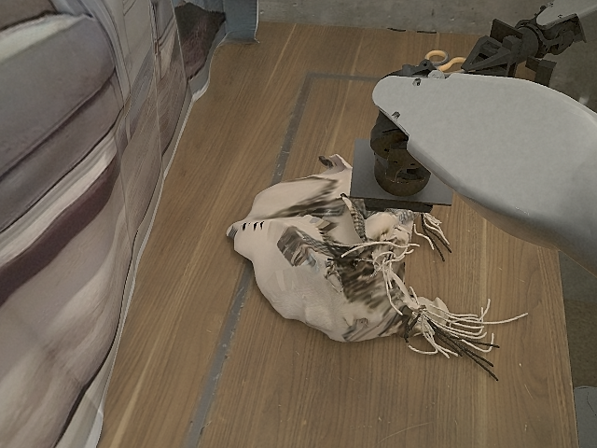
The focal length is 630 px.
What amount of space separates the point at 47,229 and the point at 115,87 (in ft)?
0.646

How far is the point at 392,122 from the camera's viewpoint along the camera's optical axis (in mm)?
505

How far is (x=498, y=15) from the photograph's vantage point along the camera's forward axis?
1.460 m

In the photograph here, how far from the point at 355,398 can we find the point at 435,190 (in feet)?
1.080

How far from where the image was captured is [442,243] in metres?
1.009

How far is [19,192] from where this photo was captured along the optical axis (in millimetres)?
673

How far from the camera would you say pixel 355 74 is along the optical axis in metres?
1.388

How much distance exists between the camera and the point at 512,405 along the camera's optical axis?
2.688ft

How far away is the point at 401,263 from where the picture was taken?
91.5 centimetres

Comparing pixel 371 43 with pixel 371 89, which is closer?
pixel 371 89

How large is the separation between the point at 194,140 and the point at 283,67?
310mm

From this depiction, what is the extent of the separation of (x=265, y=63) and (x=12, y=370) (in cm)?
94.2

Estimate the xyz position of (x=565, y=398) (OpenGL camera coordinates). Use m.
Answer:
(0.344, -0.224, -0.825)

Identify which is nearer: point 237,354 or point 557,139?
point 557,139

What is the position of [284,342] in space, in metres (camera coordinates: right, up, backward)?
(-0.019, -0.167, -0.896)

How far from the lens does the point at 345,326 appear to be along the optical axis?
0.866 metres

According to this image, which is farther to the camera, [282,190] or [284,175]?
[284,175]

